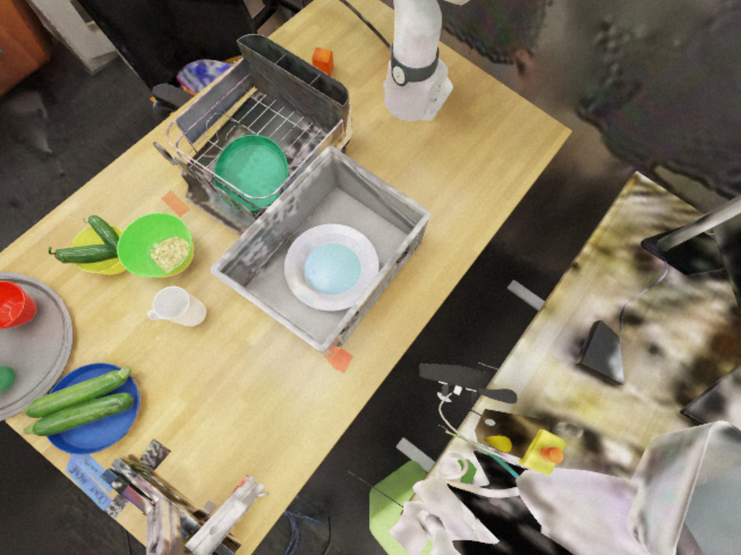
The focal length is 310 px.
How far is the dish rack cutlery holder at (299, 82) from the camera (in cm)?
75.8
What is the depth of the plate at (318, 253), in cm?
78.7
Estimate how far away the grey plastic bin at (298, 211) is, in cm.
69.8
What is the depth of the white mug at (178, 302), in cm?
68.0
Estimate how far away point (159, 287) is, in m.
0.754
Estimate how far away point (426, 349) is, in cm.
153.9
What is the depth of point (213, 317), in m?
0.746
